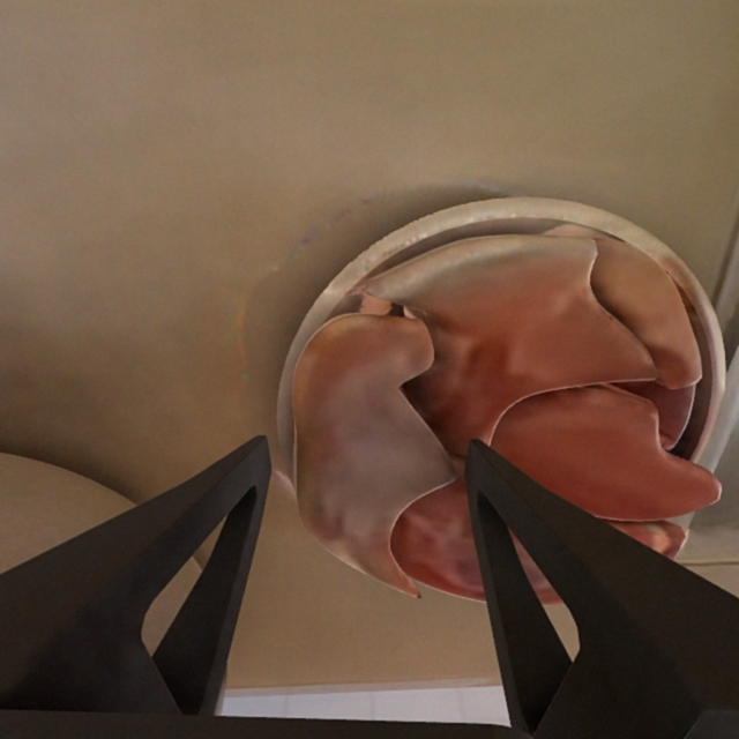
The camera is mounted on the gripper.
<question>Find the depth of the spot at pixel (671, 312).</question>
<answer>10.7 centimeters.</answer>
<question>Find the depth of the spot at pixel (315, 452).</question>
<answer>11.5 centimeters.</answer>
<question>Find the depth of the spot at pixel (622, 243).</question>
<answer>10.4 centimeters.</answer>
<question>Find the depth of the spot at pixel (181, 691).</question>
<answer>7.9 centimeters.</answer>
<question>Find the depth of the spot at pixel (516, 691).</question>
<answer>7.9 centimeters.</answer>
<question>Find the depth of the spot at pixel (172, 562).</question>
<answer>6.5 centimeters.</answer>
